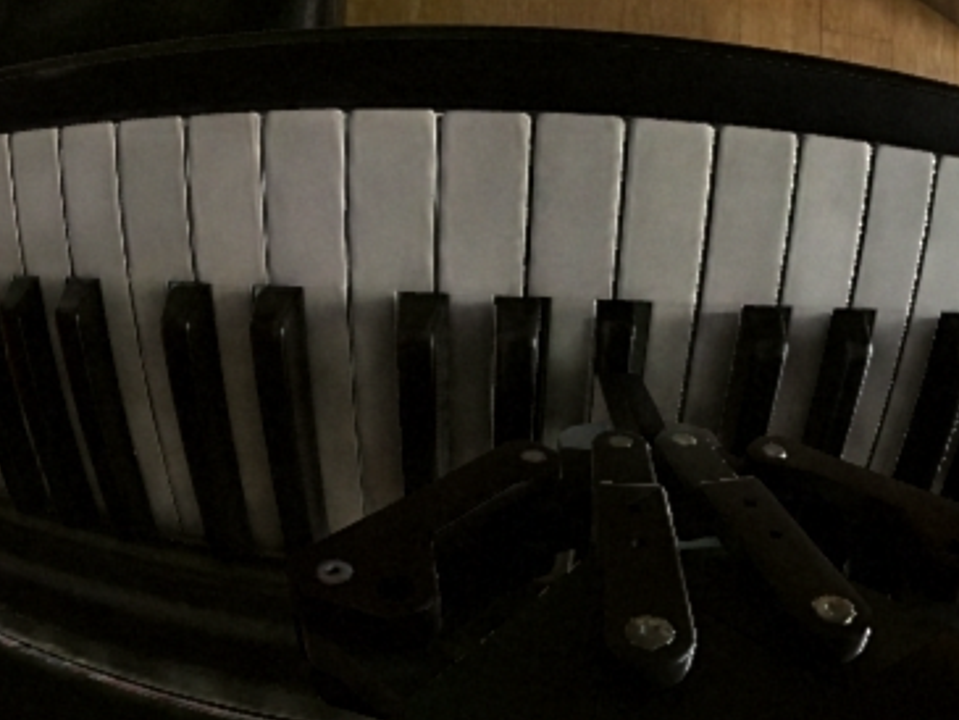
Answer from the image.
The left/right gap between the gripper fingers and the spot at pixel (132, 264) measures fourteen centimetres to the left.
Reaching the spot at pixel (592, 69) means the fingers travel one centimetre to the left, nine centimetres up and two centimetres forward.
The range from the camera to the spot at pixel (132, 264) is sixteen centimetres.
